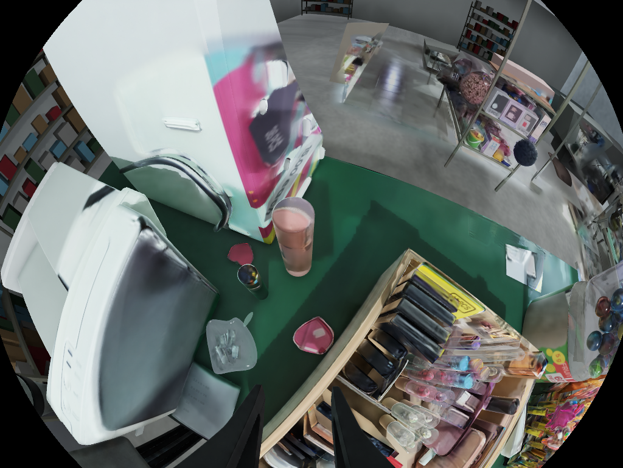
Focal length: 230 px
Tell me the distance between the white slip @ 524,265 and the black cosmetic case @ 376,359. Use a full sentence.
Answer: The distance from the white slip @ 524,265 to the black cosmetic case @ 376,359 is 366mm.
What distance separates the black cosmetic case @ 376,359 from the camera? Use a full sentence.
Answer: In camera coordinates, the black cosmetic case @ 376,359 has a depth of 186mm.
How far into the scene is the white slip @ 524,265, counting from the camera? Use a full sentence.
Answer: The scene depth at the white slip @ 524,265 is 292mm.
